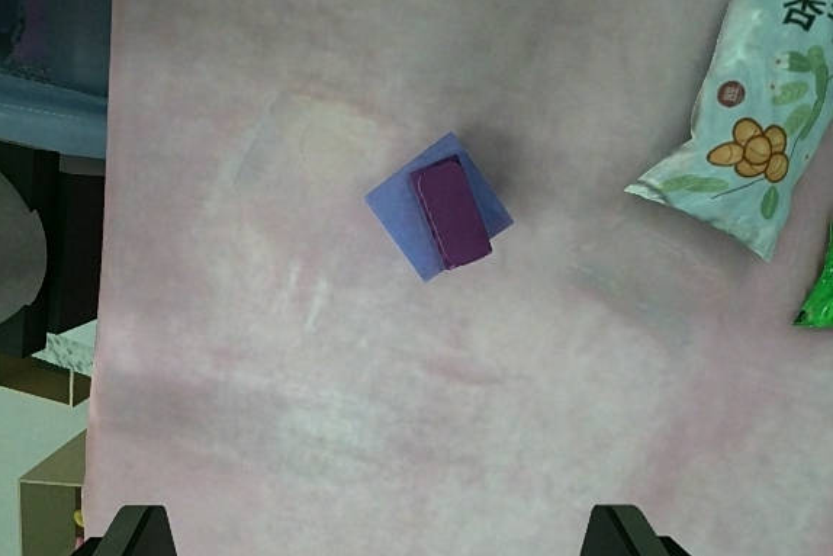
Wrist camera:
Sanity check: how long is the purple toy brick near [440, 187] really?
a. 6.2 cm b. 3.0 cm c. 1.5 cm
a
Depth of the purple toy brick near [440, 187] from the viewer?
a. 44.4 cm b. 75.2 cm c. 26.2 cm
c
